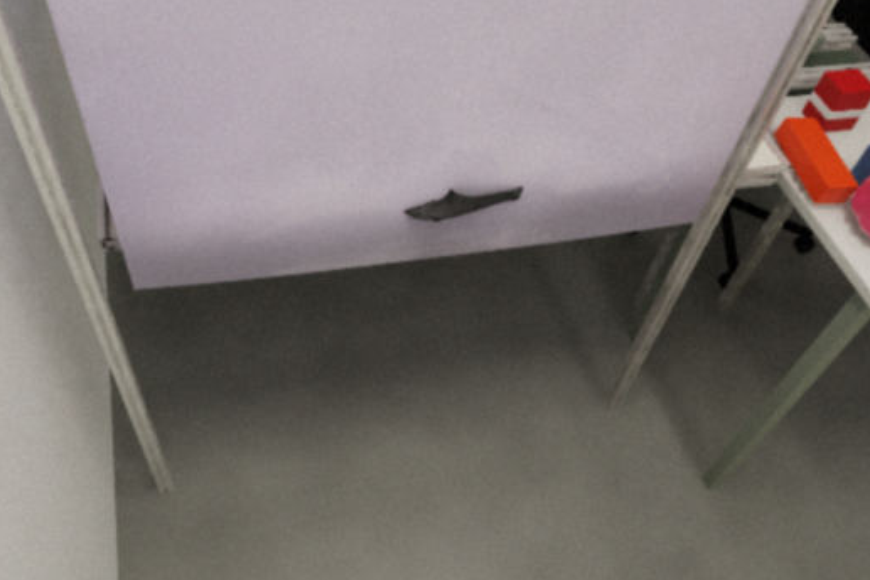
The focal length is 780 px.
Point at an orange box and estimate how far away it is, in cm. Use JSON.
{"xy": [828, 167], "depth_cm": 141.1}
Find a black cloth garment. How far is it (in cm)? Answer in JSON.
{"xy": [449, 209], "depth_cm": 129.8}
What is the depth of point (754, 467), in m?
1.978
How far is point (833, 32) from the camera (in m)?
1.722
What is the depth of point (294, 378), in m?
2.015
